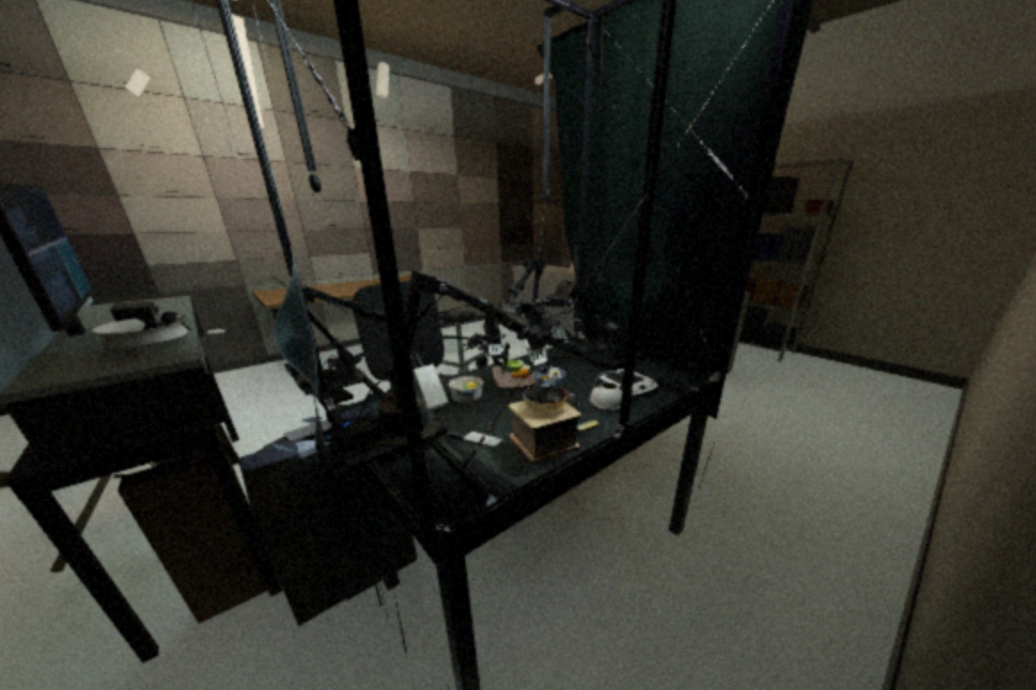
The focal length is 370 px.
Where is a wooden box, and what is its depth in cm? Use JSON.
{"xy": [551, 439], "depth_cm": 99.4}
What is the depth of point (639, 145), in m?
1.449
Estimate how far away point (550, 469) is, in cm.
96.4
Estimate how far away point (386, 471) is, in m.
0.958
